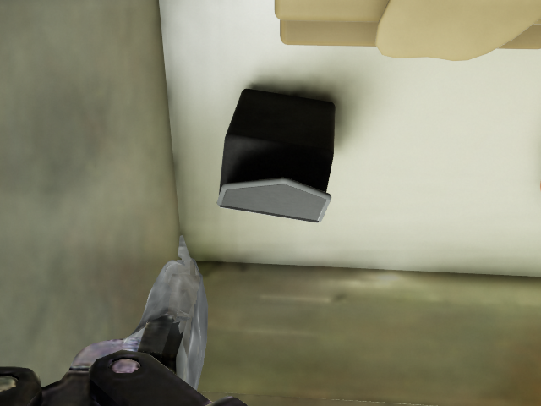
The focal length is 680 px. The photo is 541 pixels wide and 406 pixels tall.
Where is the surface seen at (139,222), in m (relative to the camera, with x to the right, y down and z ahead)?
(-0.076, 0.011, 0.390)

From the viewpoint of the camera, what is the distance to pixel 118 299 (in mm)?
358

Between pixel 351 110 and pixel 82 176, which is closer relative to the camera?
pixel 82 176

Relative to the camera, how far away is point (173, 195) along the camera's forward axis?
471 mm

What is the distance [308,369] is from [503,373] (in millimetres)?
117

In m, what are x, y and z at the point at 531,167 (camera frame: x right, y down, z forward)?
(0.171, -0.024, 0.444)

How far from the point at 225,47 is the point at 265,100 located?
4.2cm

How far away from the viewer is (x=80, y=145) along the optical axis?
0.972 feet

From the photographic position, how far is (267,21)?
412 mm

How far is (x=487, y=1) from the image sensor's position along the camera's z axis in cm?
27.6

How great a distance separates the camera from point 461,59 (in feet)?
0.953

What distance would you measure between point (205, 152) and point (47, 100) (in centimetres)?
20.5

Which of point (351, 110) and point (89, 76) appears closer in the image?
point (89, 76)

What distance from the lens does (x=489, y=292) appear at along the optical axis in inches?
18.58

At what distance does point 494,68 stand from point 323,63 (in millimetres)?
104

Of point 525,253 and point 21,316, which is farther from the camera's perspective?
point 525,253

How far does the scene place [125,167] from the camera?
361mm
